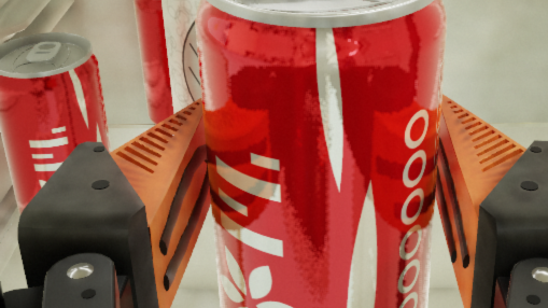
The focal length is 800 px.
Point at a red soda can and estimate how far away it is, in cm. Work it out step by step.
Pixel: (342, 178)
Opposite edges: (203, 122), (440, 122)
Size in the image = 440 − 203 = 237 px
True size ≈ 5.2 cm
Distance = focal length × true size ÷ size in the image = 800 × 5.2 ÷ 237 = 17.6 cm
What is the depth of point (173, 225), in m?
0.165
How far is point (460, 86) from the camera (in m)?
0.603
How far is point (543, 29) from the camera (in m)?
0.582
